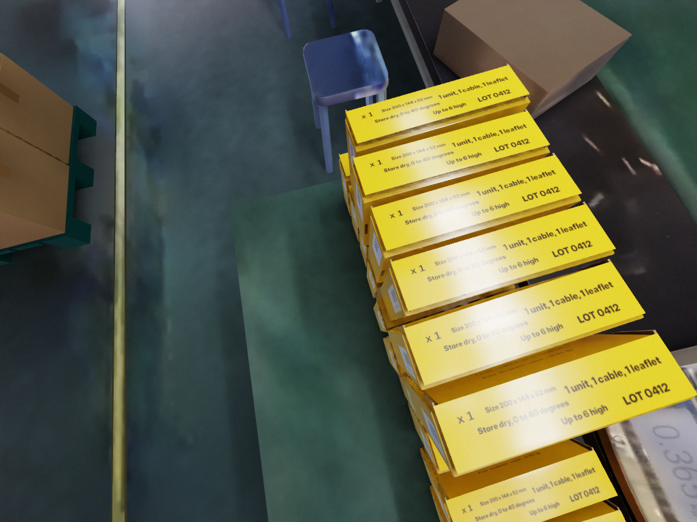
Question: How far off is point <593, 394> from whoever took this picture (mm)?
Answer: roughly 197 mm

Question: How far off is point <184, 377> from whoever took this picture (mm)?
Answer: roughly 1185 mm

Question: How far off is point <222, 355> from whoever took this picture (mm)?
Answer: roughly 1200 mm

